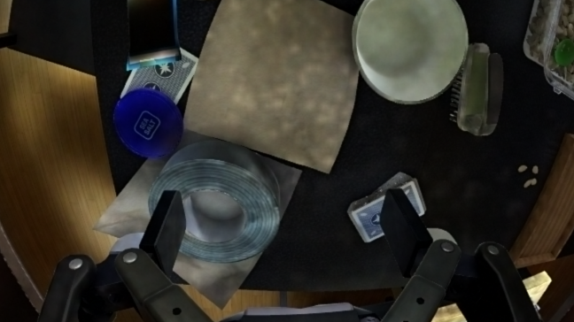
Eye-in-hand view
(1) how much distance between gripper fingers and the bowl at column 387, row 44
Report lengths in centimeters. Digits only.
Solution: 22.7
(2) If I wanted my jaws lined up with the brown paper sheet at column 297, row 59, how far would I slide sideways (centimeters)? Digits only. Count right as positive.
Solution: +2.5
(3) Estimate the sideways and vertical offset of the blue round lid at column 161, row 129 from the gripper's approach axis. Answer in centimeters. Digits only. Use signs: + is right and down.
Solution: -12.5, +4.9
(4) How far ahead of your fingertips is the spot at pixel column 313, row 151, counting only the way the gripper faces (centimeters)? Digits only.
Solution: 19.1
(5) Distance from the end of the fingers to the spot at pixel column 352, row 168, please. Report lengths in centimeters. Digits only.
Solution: 24.0
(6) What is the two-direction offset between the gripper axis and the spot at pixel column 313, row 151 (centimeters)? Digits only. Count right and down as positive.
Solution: +4.7, +7.7
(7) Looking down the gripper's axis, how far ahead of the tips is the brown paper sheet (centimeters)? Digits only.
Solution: 19.4
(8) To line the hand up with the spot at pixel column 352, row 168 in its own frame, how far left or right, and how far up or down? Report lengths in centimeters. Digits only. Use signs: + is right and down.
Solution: +9.8, +10.1
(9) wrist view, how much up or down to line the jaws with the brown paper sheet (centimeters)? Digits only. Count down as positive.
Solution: -2.7
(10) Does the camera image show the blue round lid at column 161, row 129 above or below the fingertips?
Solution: above
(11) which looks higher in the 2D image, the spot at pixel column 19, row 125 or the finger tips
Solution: the spot at pixel column 19, row 125
